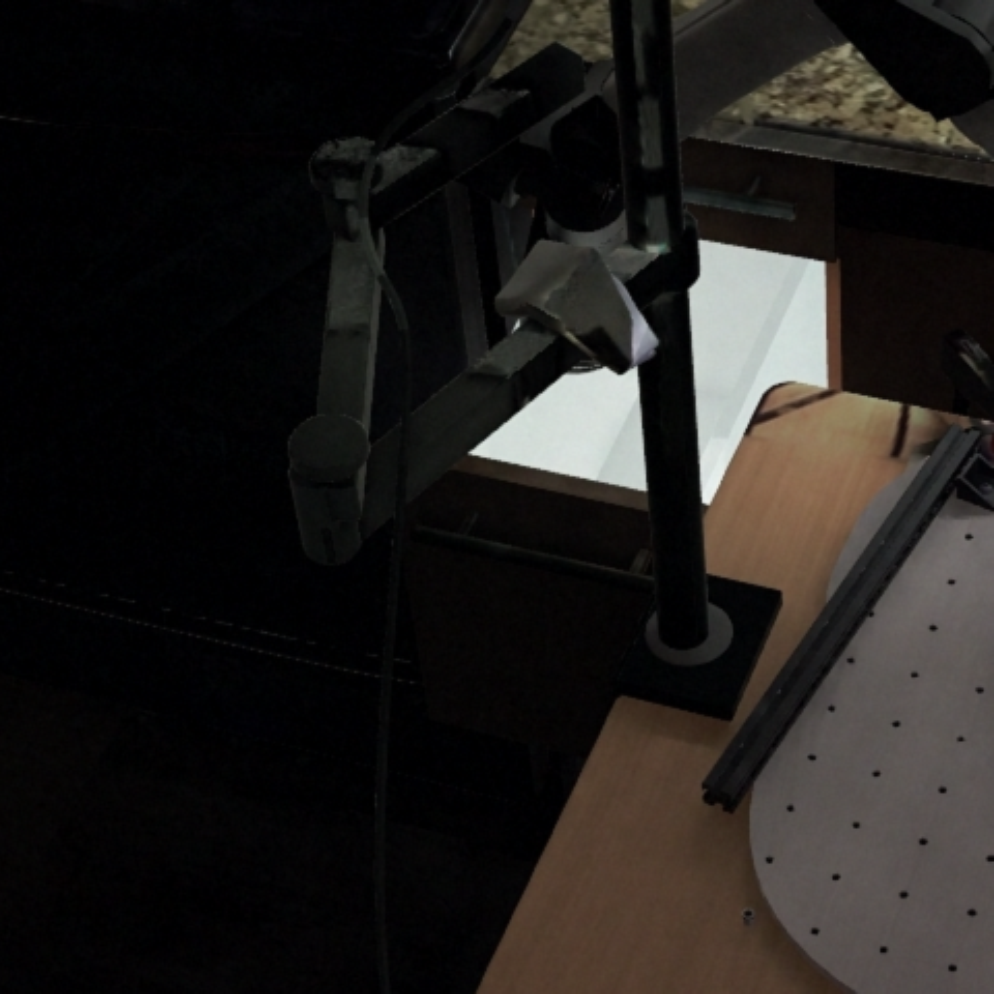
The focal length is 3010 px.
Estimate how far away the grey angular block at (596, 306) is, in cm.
165.1
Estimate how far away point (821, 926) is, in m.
1.702
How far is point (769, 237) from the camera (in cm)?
219.8
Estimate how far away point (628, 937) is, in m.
1.726
